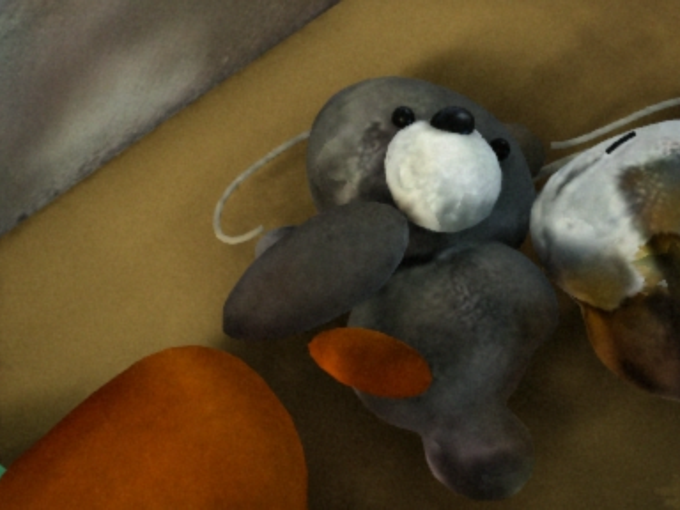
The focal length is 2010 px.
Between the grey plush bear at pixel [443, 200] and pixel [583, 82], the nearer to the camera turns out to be the grey plush bear at pixel [443, 200].
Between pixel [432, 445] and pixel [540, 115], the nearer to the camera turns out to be pixel [432, 445].
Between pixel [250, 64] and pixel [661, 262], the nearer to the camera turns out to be pixel [661, 262].
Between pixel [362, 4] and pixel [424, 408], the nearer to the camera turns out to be pixel [424, 408].
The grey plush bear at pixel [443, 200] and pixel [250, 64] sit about 71 mm from each other.
